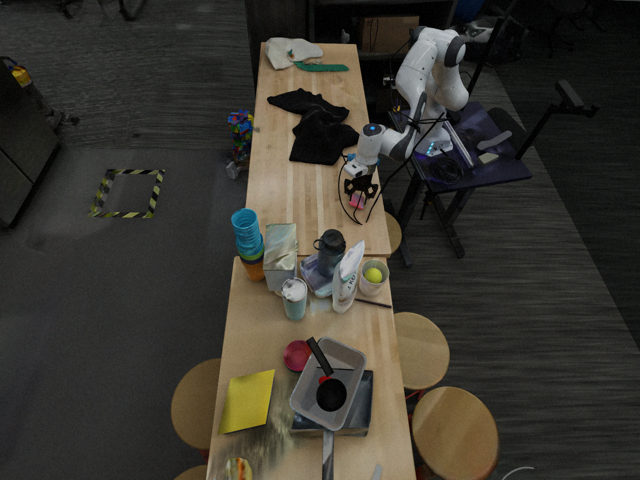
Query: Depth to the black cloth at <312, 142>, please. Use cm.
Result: 169 centimetres
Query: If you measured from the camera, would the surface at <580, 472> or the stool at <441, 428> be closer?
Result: the stool at <441, 428>
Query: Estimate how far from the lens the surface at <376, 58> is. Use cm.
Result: 264 centimetres
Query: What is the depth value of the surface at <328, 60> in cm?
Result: 215 centimetres
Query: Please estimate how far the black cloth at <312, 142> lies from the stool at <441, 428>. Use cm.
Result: 132 centimetres
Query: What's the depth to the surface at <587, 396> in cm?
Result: 213 centimetres
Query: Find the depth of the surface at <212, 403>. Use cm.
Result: 139 centimetres
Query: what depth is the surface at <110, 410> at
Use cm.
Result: 197 centimetres
